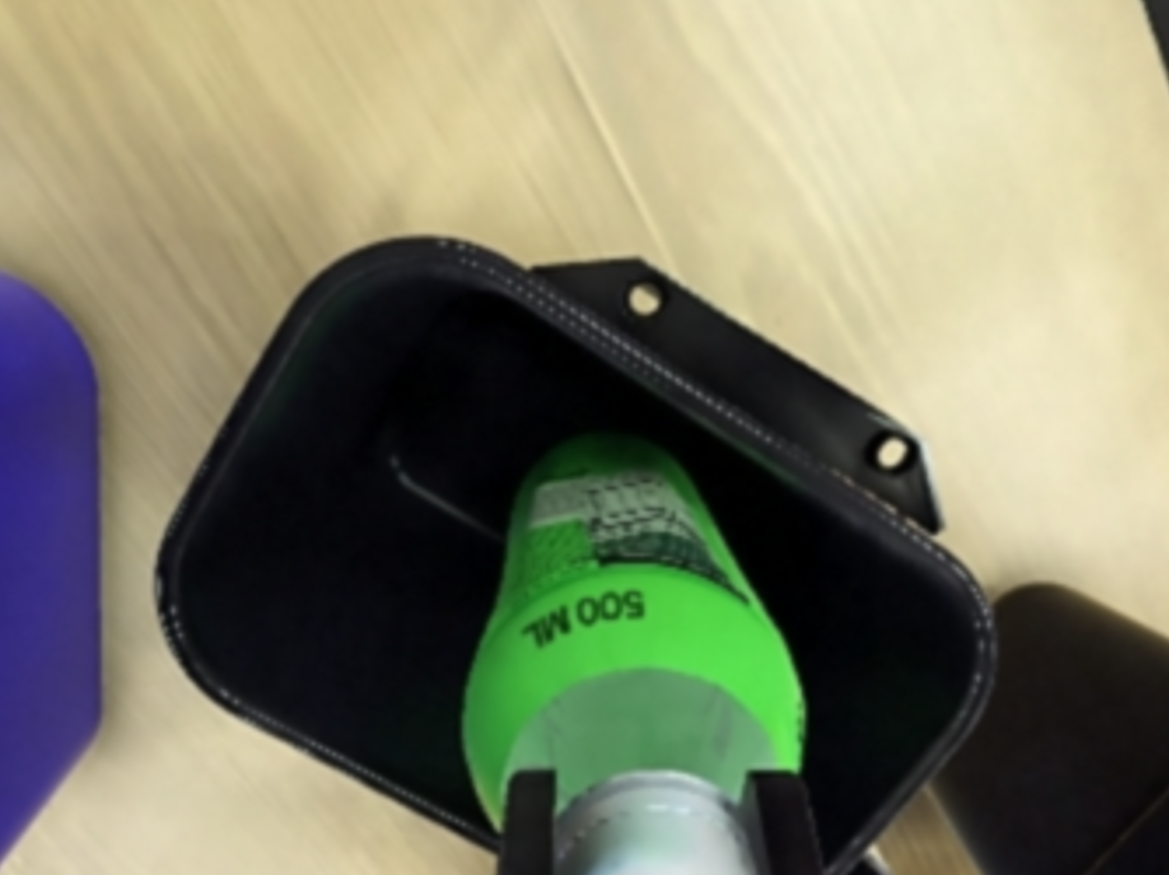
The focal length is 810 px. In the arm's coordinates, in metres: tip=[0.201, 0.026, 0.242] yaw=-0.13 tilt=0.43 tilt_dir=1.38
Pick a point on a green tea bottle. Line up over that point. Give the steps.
Green tea bottle: pixel (586, 617)
Spot straight below the gripper: (592, 499)
Offset right in the image ≈ -0.008 m
Offset up in the image ≈ 0.018 m, ignoring height (the point only appears below the landing spot because of the viewpoint)
Image right, in the arm's axes = (cos(yaw), sin(yaw)) = (cos(-0.13), sin(-0.13)) = (0.992, -0.130)
Image up, in the arm's axes = (-sin(yaw), cos(yaw)) = (0.130, 0.992)
Move = offset right · image right + offset up · image up = -0.008 · (0.992, -0.130) + 0.018 · (0.130, 0.992) = (-0.006, 0.019) m
Target = tip + move = (0.201, 0.026) + (-0.006, 0.019) = (0.195, 0.045) m
Length of the move = √((-0.006)² + 0.019²) = 0.01992 m
Lined up to begin with (within 0.02 m)? 0.01992 < 0.02, so yes
